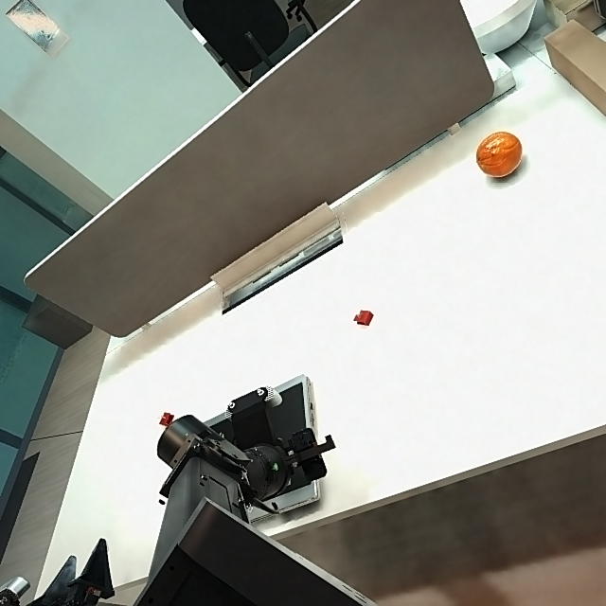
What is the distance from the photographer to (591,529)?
108.9 centimetres

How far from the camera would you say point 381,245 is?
944 millimetres

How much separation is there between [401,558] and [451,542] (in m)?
0.156

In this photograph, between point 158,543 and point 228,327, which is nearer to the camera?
point 158,543

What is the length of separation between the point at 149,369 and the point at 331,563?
2.712 ft

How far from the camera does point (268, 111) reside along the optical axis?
934mm

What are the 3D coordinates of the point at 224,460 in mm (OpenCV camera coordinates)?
(-69, 138, 404)

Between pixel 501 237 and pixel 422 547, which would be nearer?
pixel 501 237

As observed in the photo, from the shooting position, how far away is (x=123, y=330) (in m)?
1.378

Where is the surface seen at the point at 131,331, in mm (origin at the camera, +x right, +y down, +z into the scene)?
(-516, 87, 1384)

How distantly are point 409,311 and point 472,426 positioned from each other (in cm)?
24.0

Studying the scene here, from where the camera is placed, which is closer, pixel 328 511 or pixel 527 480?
pixel 328 511

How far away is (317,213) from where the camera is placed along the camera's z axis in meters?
1.083

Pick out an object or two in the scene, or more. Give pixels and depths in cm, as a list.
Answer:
- orange fruit [499, 144]: 79.3 cm

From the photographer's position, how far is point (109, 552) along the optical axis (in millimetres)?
934

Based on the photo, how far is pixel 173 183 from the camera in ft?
3.396

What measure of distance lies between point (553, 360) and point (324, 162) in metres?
0.637

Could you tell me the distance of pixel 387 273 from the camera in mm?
888
